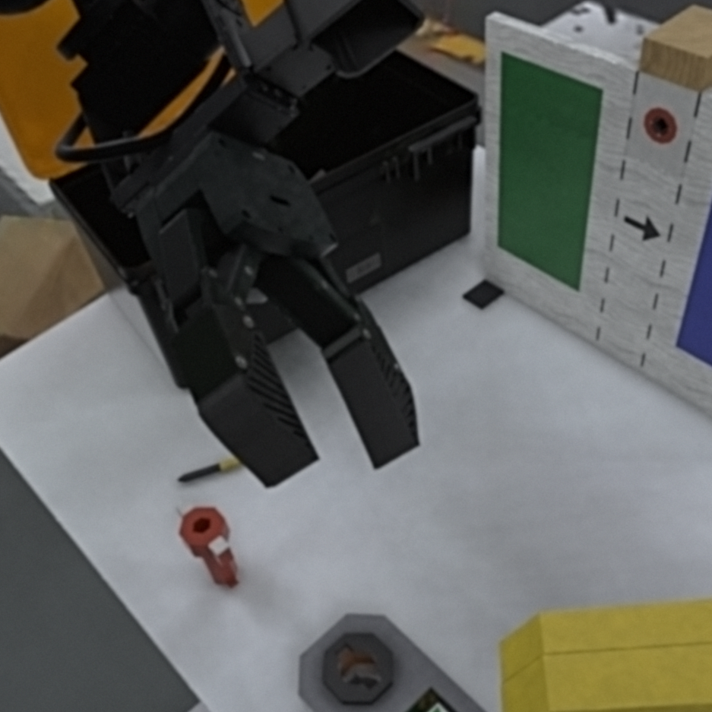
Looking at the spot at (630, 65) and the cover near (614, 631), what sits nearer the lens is the cover near (614, 631).
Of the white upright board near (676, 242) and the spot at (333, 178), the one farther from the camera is the spot at (333, 178).
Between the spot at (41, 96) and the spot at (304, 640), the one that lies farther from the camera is the spot at (41, 96).
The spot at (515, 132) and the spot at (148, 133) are 13.0 inches apart.
